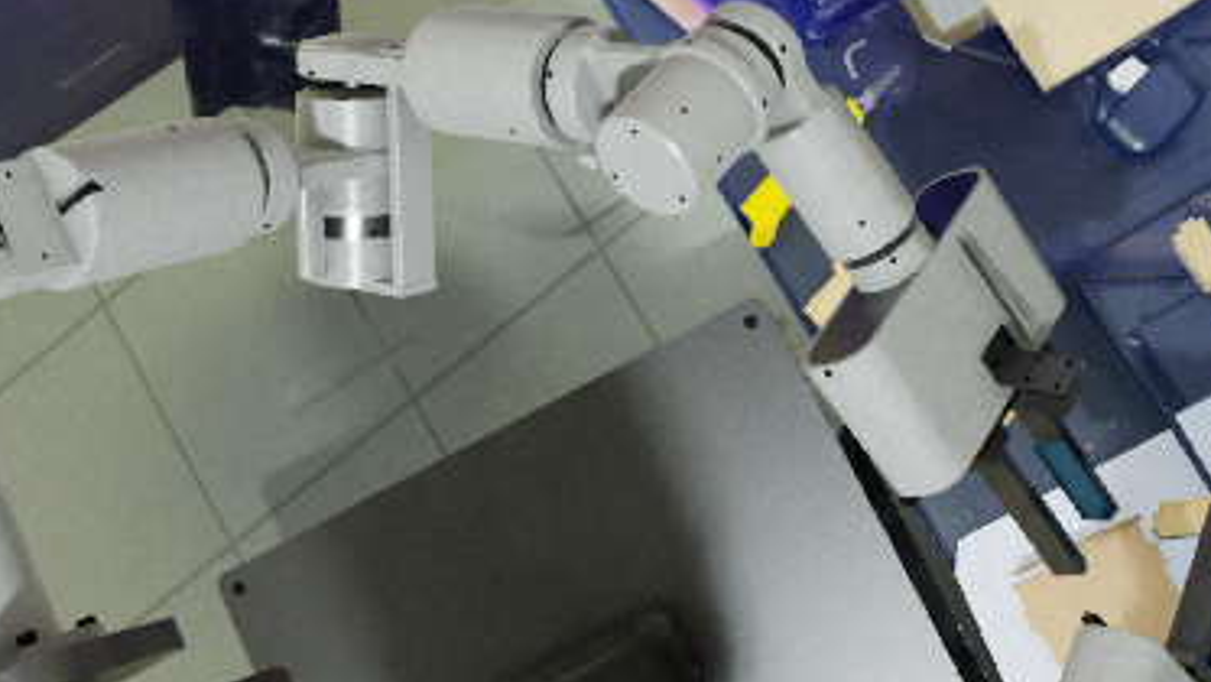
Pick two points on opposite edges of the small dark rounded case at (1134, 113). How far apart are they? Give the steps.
True span: about 6.2 cm
Edges: (1105, 142), (1178, 70)
Span in the image = sqrt((1178 - 1105)^2 + (142 - 70)^2) = 103 px
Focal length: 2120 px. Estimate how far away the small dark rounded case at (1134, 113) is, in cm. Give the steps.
Distance = focal length * true span / span in the image = 2120 * 6.2 / 103 = 127.6 cm
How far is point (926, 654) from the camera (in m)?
1.761
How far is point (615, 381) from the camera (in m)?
1.865
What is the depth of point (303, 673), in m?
1.911
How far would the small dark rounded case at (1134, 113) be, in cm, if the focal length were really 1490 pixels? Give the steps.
Distance = focal length * true span / span in the image = 1490 * 6.2 / 103 = 89.7 cm
